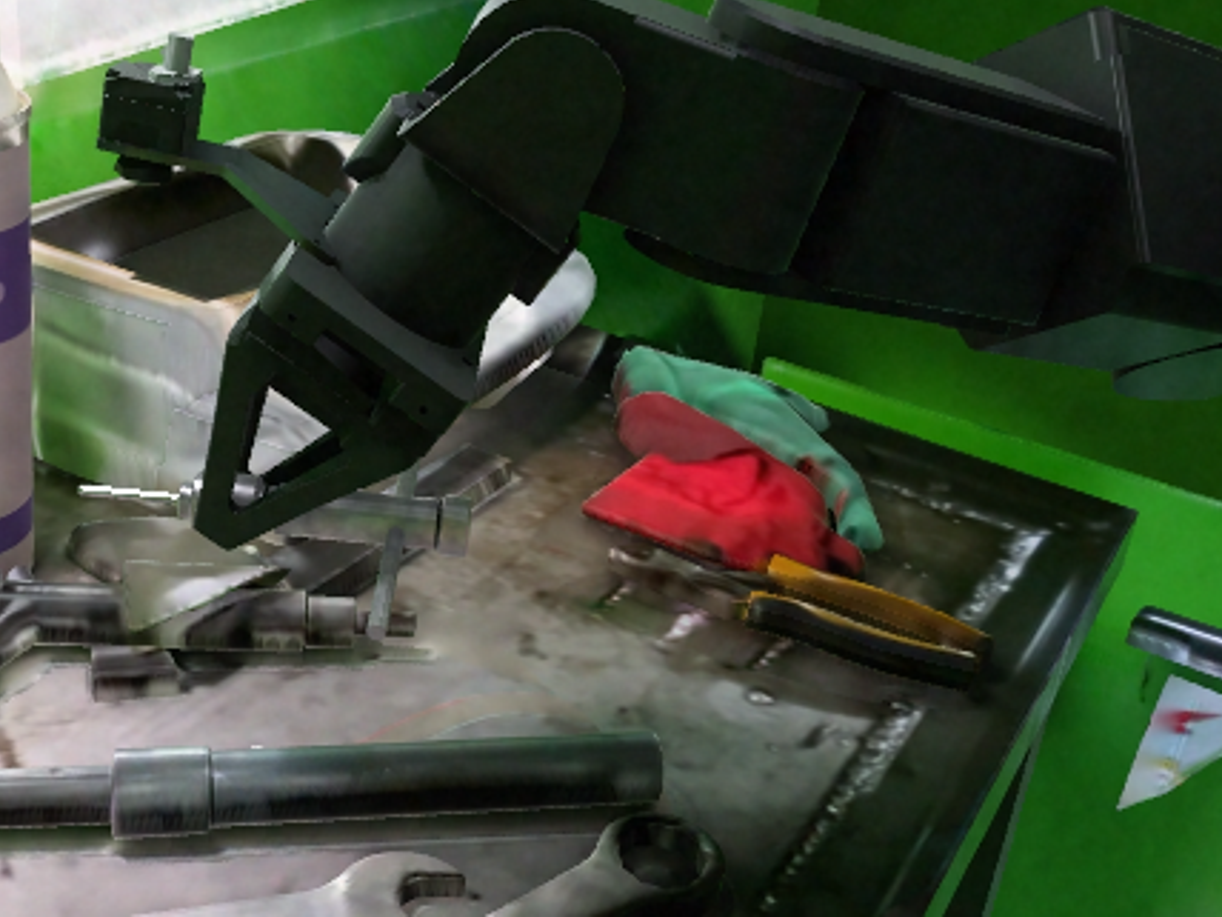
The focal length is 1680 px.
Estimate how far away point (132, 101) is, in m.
0.489
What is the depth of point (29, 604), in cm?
63.3
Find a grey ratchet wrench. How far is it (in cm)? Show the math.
Location: (141, 792)
Edge pixels: (225, 751), (229, 824)
Size in the image = √((229 − 225)² + (824 − 751)²) = 73 px
Physical size ≈ 2.4 cm
Distance from the camera = focal length × physical size ÷ size in the image = 1680 × 2.4 ÷ 73 = 55.2 cm
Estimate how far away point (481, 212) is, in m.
0.479
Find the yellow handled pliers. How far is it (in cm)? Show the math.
Location: (906, 641)
Edge pixels: (624, 545), (984, 665)
Size in the image = √((984 − 624)² + (665 − 545)²) = 379 px
Physical size ≈ 16.2 cm
Distance from the camera = focal length × physical size ÷ size in the image = 1680 × 16.2 ÷ 379 = 71.8 cm
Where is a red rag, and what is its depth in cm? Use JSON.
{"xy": [726, 498], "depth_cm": 79.6}
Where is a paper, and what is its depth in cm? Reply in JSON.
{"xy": [1177, 735], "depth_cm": 97.1}
